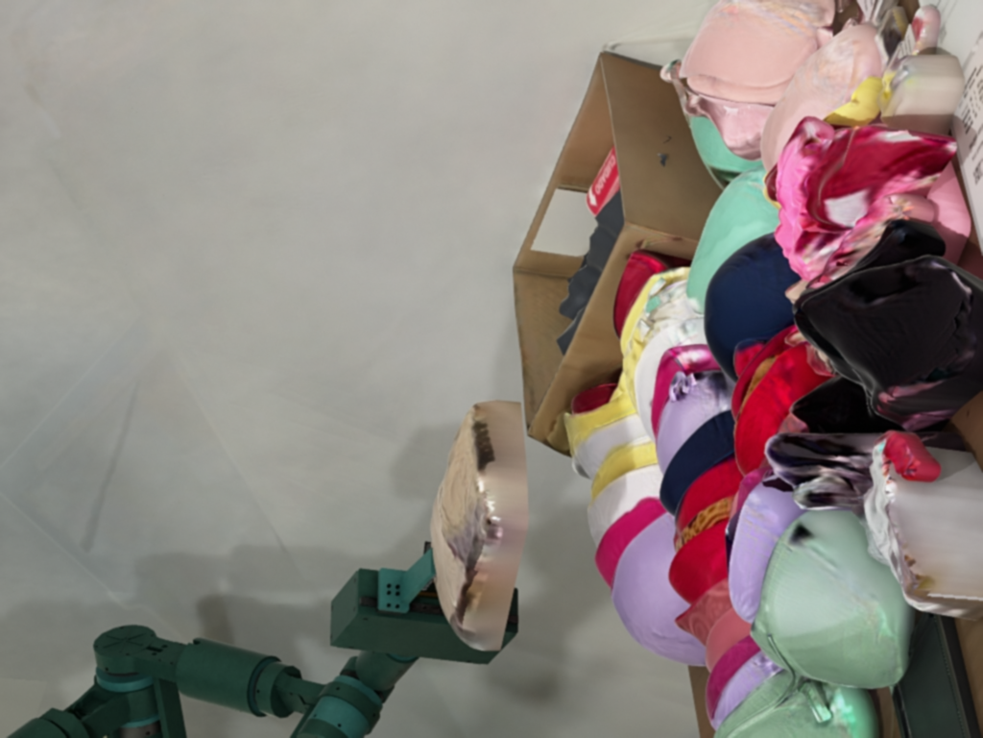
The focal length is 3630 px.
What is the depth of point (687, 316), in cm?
316.6
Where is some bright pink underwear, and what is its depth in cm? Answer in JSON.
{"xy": [807, 136], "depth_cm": 285.0}
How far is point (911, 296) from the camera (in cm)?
273.6
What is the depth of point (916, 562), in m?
2.689
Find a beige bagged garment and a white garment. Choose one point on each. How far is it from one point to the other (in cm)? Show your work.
Beige bagged garment: at (485, 516), depth ≈ 298.8 cm
White garment: at (928, 521), depth ≈ 269.1 cm
Difference in the image plane ≈ 33.0 cm
Depth difference = 298.8 − 269.1 = 29.7 cm
Straight-line distance = √(difference in the image plane² + depth difference²) = √(33.0² + 29.7²) = 44.4 cm
